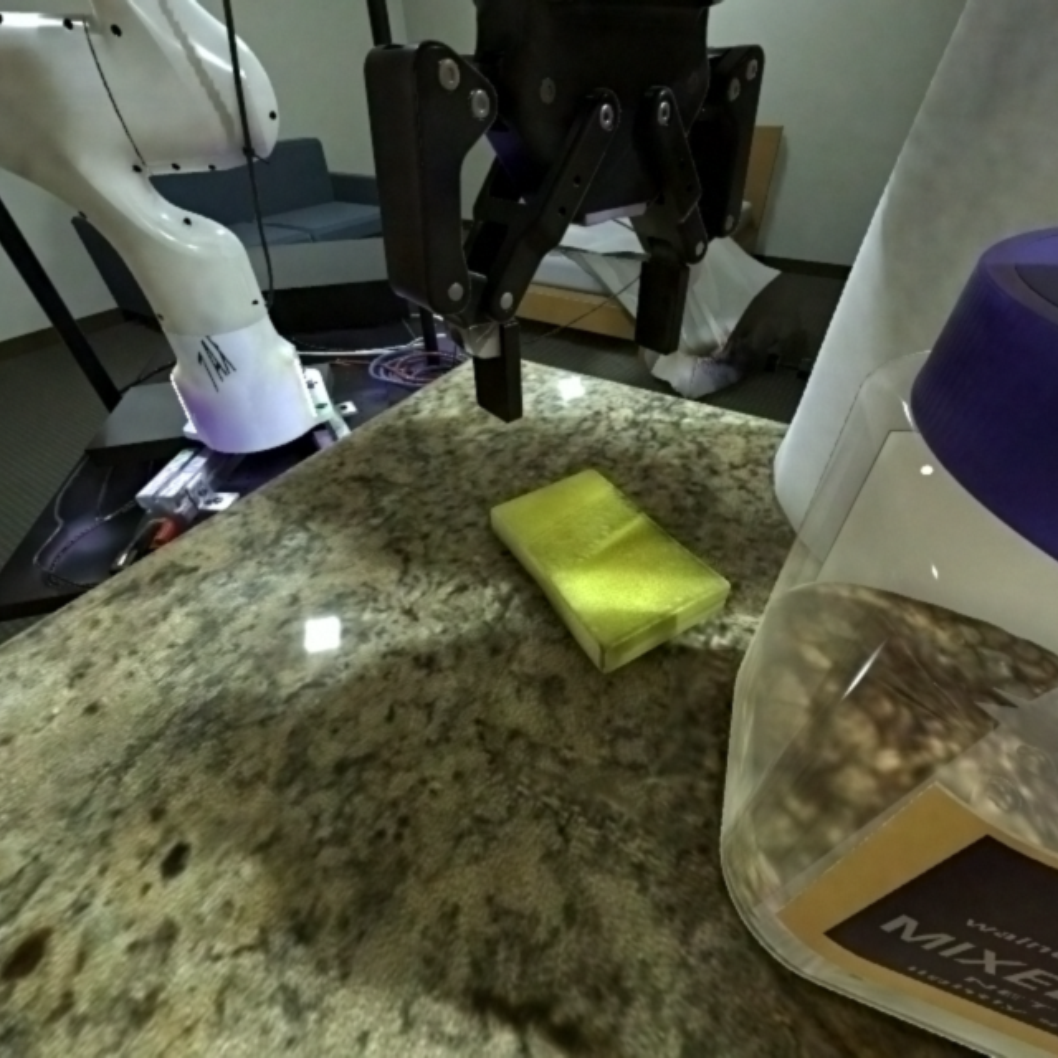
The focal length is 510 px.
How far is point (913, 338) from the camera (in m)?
0.193
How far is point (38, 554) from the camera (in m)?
0.599
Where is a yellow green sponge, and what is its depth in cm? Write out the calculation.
Position in the image: (581, 544)
Endpoints: (550, 601), (654, 522)
Size in the image = √((654 − 550)² + (601 − 522)²) = 131 px
Physical size ≈ 6.9 cm
Depth = focal length × physical size ÷ size in the image = 510 × 6.9 ÷ 131 = 26.9 cm
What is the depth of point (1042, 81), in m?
0.142
